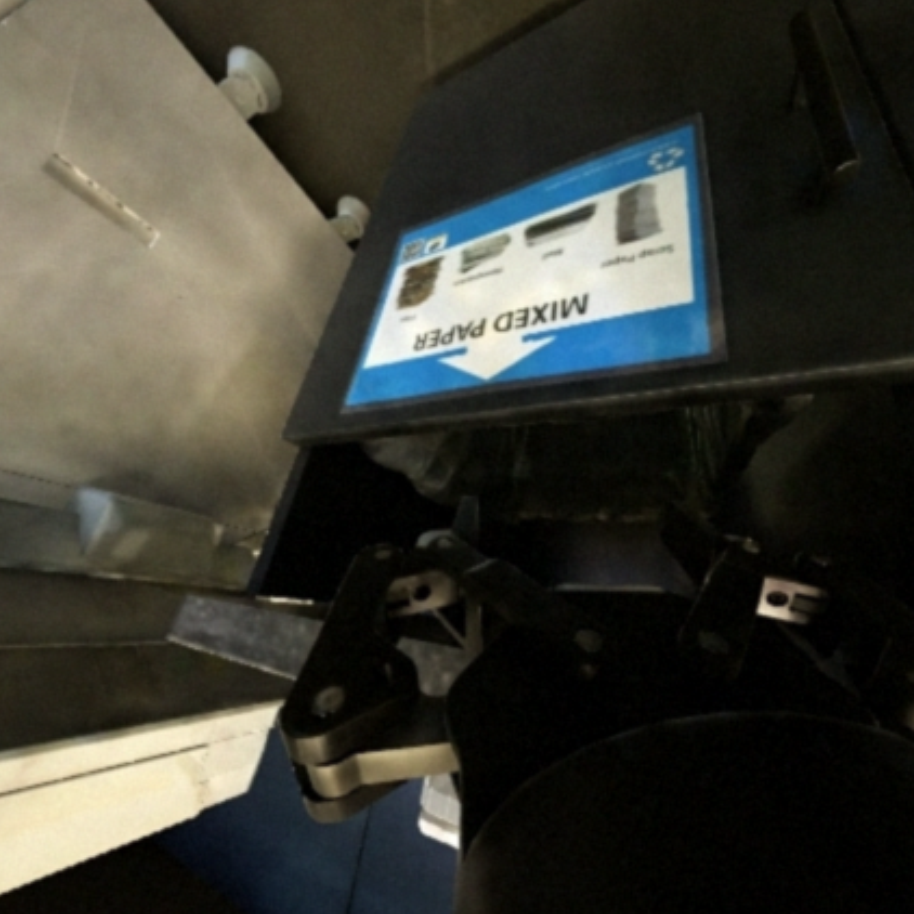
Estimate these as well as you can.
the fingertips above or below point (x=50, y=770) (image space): Above.
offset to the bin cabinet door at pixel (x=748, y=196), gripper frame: Right 125 millimetres, up 162 millimetres and forward 119 millimetres.
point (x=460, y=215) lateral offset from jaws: Left 76 millimetres.
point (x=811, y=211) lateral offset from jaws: Right 147 millimetres.
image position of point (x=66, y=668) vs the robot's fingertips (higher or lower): Lower.
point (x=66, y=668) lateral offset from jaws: Left 367 millimetres.
